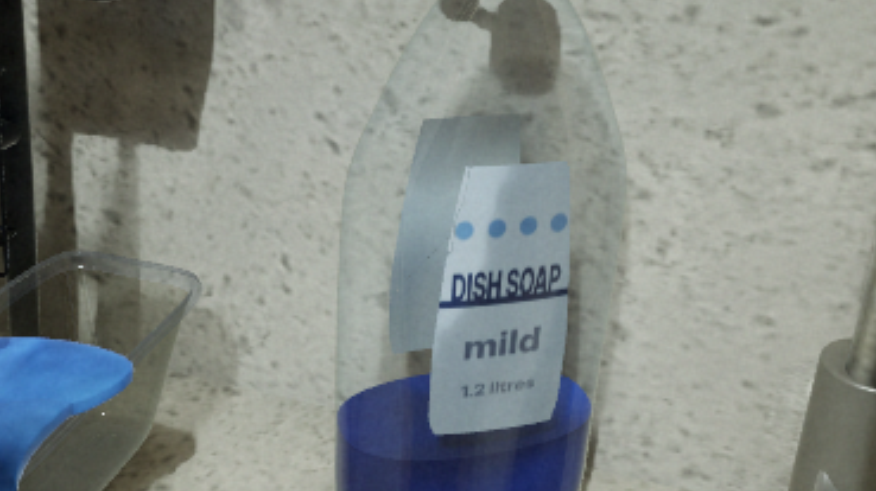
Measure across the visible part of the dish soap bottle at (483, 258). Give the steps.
Physical size ≈ 11.9 cm
Endpoints: (339, 250), (617, 267)
Apparent size = √((617 - 339)² + (267 - 250)²) = 279 px
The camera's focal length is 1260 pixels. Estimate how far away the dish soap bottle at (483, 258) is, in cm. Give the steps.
Distance = focal length · physical size / apparent size = 1260 · 11.9 / 279 = 53.7 cm
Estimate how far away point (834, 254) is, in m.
0.560
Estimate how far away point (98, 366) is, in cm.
50.9
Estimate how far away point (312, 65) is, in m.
0.588
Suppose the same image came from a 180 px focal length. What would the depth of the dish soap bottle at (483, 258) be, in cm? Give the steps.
Distance = focal length · physical size / apparent size = 180 · 11.9 / 279 = 7.7 cm
